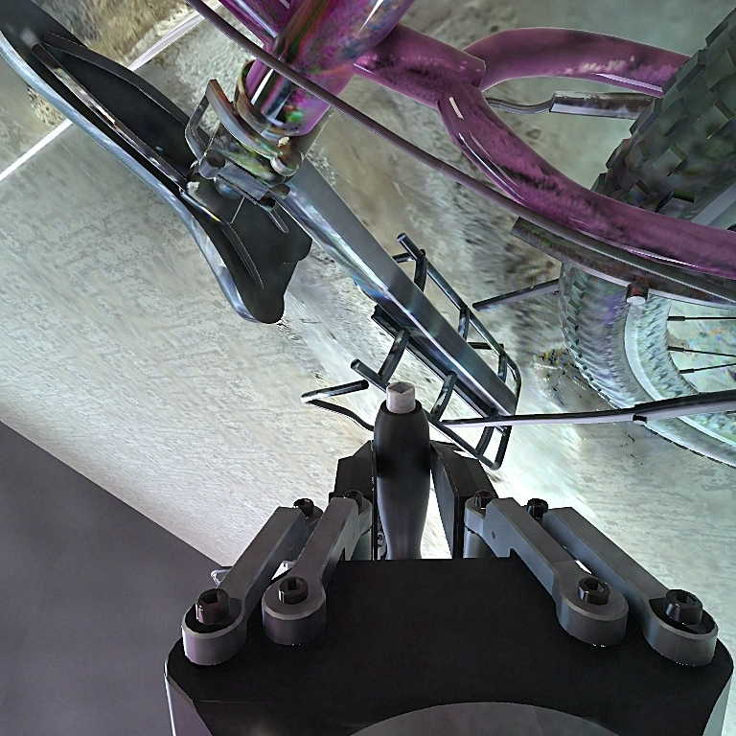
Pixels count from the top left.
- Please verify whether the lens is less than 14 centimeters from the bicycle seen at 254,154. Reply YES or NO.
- NO
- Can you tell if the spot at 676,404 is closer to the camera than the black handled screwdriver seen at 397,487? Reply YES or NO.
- NO
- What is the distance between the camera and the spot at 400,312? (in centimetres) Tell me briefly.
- 41.3 centimeters.
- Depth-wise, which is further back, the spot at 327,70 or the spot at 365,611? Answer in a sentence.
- The spot at 327,70, it's more distant.
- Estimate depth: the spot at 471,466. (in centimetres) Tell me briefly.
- Approximately 15.5 centimeters.
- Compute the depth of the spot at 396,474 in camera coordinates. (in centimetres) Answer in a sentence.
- The depth is 17.7 centimeters.
